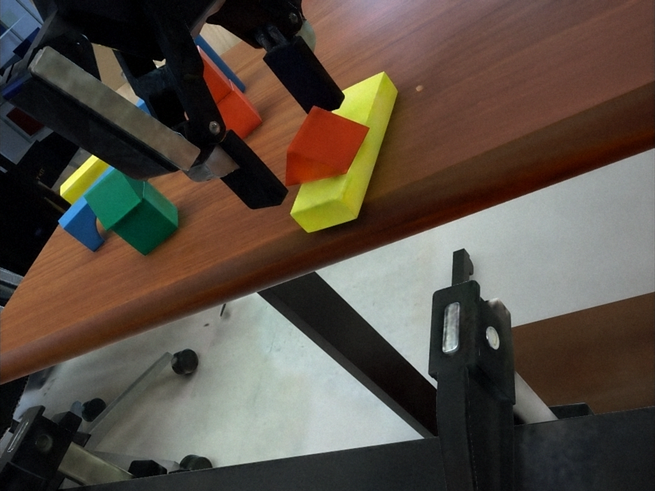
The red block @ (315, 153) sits 262mm from the camera.
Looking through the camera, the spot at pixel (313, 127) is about 269mm away.
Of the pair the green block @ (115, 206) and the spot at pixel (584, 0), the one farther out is the green block @ (115, 206).
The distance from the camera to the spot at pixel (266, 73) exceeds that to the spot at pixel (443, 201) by 228mm.
